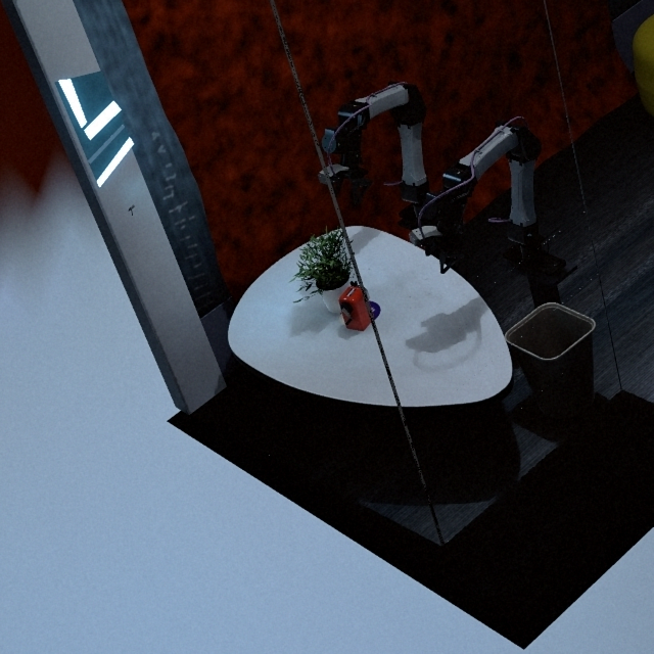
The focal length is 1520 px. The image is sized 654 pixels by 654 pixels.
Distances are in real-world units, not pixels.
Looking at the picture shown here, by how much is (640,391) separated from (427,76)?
1356 millimetres

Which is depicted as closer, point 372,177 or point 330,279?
point 330,279

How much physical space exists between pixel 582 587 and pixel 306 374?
101.3 cm

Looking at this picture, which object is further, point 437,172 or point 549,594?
point 437,172

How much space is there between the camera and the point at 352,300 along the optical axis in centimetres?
435.6

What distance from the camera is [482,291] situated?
490.7 centimetres

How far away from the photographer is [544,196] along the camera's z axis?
206.48 inches

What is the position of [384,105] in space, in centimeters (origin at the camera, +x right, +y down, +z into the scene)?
(16.9, -64.7, 443.5)

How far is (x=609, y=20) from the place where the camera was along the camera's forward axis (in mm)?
5530

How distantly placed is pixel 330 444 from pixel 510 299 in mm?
788

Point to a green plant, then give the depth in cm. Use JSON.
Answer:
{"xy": [333, 288], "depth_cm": 447.5}

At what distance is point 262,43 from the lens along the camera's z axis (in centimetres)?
455.6

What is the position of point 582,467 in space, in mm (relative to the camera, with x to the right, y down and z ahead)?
(701, 385, 4153)

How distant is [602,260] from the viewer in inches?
191.74

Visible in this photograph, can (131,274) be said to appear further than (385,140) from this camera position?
No

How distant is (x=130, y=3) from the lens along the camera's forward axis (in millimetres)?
4202

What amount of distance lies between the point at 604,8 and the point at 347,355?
6.320 feet

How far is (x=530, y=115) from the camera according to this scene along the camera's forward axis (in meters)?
5.41
